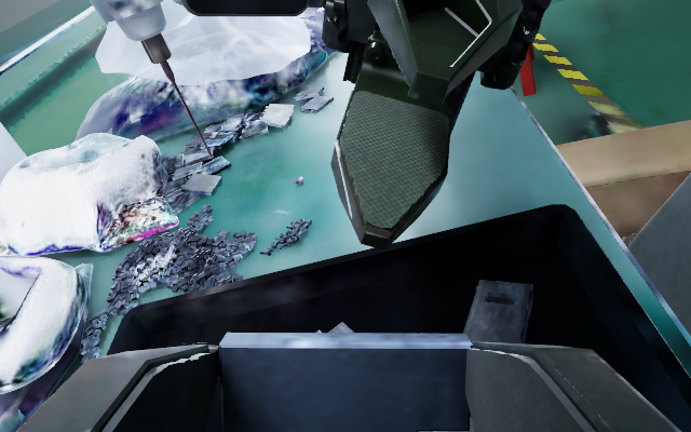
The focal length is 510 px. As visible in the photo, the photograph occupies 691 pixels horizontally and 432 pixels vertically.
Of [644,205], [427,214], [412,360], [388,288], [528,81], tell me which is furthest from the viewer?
[528,81]

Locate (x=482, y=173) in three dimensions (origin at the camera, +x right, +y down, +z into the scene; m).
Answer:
(0.068, -0.021, 0.257)

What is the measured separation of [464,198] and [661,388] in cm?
12.4

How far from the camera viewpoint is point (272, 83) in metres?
0.41

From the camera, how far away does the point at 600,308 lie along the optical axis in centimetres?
16.7

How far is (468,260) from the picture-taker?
0.20 metres

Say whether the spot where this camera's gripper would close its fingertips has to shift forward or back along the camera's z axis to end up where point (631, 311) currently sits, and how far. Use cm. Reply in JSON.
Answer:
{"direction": "forward", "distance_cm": 6.3}

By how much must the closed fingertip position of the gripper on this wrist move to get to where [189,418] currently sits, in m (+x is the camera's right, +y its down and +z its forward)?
(-0.022, 0.003, -0.019)

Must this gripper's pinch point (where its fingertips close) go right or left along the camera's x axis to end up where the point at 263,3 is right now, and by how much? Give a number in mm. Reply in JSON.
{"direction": "left", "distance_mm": 27}

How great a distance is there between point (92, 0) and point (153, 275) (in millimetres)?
128

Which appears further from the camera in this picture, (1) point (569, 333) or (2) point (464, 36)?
(1) point (569, 333)

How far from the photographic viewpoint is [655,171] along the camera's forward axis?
93.2 centimetres

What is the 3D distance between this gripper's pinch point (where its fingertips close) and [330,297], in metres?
0.12

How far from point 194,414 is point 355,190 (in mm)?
59

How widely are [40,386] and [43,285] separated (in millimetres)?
42

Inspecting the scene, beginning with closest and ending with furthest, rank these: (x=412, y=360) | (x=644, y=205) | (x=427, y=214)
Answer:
(x=412, y=360) → (x=427, y=214) → (x=644, y=205)

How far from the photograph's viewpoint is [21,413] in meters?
0.21

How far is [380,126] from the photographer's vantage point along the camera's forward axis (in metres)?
0.13

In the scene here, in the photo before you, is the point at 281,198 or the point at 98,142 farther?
the point at 98,142

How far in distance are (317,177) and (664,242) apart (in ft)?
0.72

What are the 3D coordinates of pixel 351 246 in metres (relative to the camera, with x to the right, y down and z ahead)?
(0.003, 0.014, 0.241)

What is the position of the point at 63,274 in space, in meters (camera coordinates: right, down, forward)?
(-0.121, 0.025, 0.221)

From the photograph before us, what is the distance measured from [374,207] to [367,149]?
0.02m

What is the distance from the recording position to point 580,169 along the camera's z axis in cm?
96.9

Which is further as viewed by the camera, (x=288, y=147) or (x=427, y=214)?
(x=288, y=147)

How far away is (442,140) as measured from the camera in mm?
134

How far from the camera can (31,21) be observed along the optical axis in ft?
4.83
